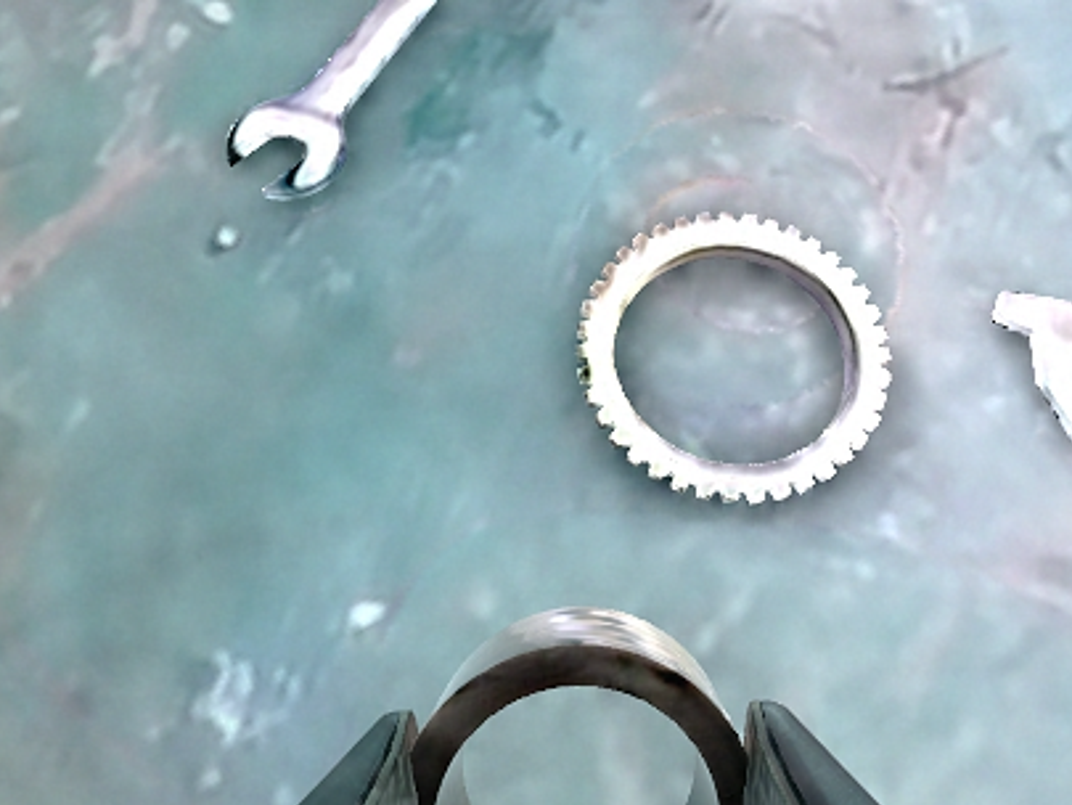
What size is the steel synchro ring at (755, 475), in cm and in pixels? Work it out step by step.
Actual span ≈ 8.0 cm
Edges: (577, 357), (889, 357)
Span in the image = 889 - 577 = 312 px
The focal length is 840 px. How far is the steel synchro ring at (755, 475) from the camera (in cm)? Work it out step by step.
Depth = focal length * actual span / span in the image = 840 * 8.0 / 312 = 21.5 cm
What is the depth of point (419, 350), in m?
0.217
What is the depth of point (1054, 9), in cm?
27.4
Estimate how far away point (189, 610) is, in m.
0.191
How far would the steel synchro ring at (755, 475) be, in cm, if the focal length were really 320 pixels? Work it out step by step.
Depth = focal length * actual span / span in the image = 320 * 8.0 / 312 = 8.2 cm
